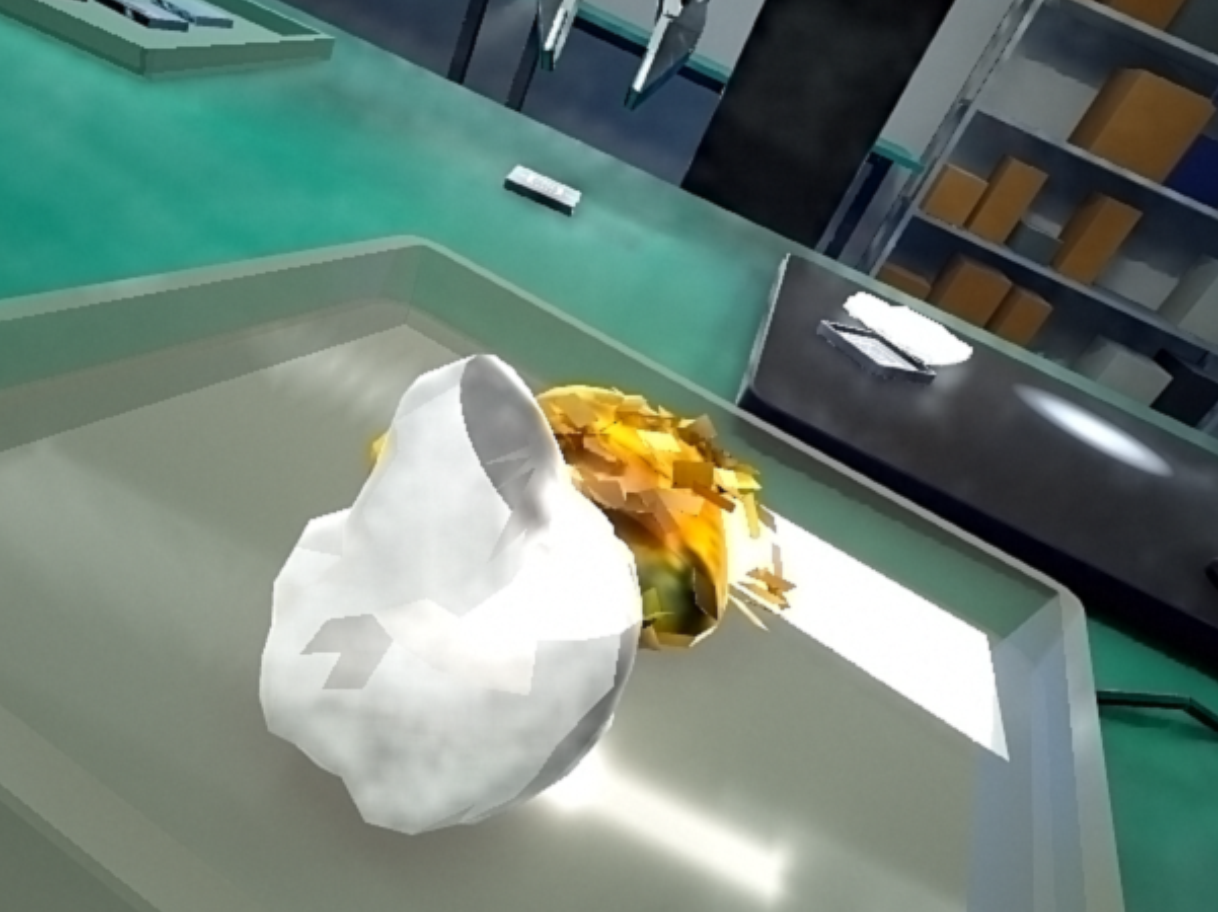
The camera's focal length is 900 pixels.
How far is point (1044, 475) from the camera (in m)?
0.327
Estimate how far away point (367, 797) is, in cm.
11.2
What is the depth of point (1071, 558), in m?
0.269
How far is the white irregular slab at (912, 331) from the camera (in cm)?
42.8
